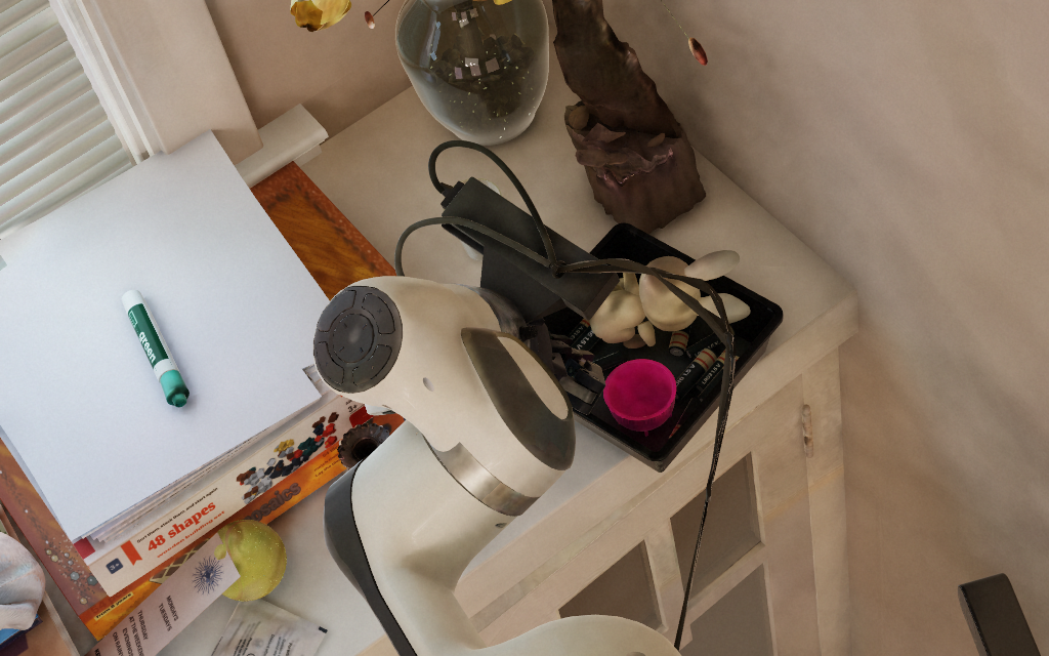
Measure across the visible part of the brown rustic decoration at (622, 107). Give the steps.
Real size ≈ 8.7 cm
Edges: (567, 132), (656, 92)
Size in the image = √((656 - 567)² + (132 - 92)²) = 98 px
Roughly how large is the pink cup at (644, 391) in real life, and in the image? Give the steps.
Real size ≈ 5.9 cm
Edges: (613, 416), (670, 371)
Size in the image = √((670 - 613)² + (416 - 371)²) = 73 px
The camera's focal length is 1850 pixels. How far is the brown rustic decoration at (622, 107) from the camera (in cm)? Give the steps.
Distance = focal length × real size / size in the image = 1850 × 8.7 / 98 = 164.2 cm
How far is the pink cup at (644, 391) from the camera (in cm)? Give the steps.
Distance = focal length × real size / size in the image = 1850 × 5.9 / 73 = 149.5 cm
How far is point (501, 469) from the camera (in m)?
1.158
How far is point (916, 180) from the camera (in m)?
1.349
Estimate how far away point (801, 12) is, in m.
1.348
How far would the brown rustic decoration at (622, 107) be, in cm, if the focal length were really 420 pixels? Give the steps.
Distance = focal length × real size / size in the image = 420 × 8.7 / 98 = 37.3 cm
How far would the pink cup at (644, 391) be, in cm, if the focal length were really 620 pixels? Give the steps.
Distance = focal length × real size / size in the image = 620 × 5.9 / 73 = 50.1 cm
